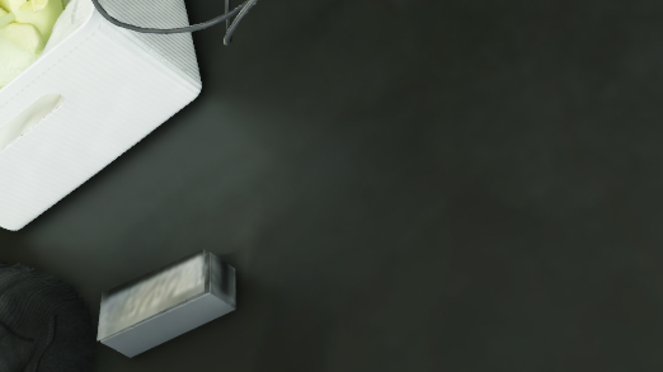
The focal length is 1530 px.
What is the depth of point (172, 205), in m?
1.438
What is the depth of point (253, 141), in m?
1.412
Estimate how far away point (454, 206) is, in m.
1.237
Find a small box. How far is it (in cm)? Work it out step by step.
Position in the image: (180, 301)
Endpoints: (97, 333), (234, 273)
Size in the image = sqrt((234 - 97)^2 + (333 - 273)^2) = 150 px
Actual size ≈ 13.3 cm
Depth = focal length * actual size / size in the image = 1530 * 13.3 / 150 = 135.7 cm
